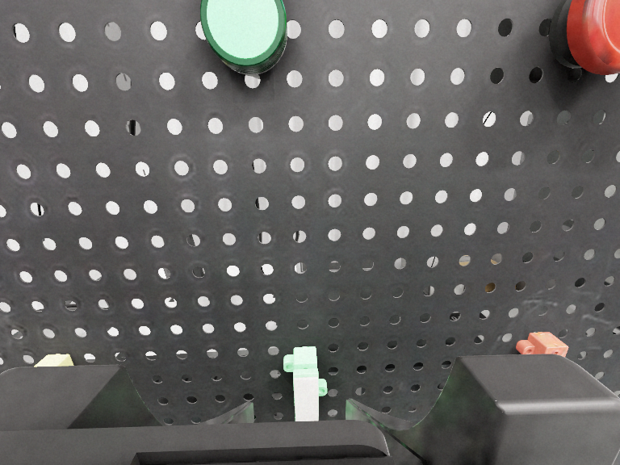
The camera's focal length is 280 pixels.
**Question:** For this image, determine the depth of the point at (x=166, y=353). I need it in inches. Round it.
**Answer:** About 6 inches

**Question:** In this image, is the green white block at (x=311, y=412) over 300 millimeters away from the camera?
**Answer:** No

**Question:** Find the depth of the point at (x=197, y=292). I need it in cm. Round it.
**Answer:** About 13 centimeters

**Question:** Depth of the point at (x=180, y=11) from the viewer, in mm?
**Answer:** About 98 millimeters

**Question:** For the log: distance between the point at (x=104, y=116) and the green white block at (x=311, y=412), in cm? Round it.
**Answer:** About 16 centimeters

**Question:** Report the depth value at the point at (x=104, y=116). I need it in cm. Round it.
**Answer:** About 11 centimeters

